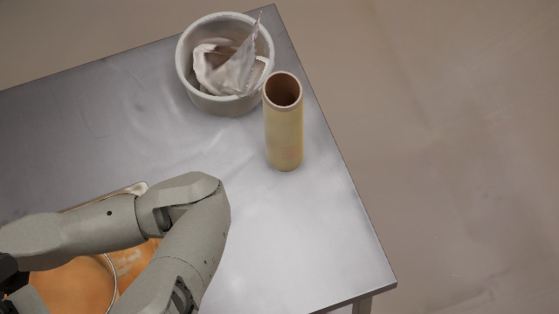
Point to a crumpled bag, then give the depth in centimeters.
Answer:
(236, 71), 304.6 centimeters

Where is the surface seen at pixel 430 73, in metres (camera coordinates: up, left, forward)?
(0.261, -0.472, 4.165)

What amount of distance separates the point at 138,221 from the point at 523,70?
1.938 metres

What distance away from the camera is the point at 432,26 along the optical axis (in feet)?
13.923

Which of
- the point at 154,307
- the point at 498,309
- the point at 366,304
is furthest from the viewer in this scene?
the point at 498,309

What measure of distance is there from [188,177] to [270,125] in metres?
0.369

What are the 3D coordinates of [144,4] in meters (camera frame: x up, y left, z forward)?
(0.493, 0.436, 4.299)

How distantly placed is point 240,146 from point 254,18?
35.7 centimetres

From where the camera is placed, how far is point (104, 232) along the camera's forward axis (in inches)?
101.49

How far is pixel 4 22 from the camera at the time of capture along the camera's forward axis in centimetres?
427.7

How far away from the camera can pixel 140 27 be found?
4.260m

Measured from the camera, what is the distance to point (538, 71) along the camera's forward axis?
4.162 meters

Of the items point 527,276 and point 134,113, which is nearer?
point 134,113

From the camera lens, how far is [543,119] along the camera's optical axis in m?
4.086

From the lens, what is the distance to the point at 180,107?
317.0cm

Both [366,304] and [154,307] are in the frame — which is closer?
[154,307]

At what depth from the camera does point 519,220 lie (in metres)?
3.934

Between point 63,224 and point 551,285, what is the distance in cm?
174.6

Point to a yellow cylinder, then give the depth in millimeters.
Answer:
[281,130], 2896 millimeters
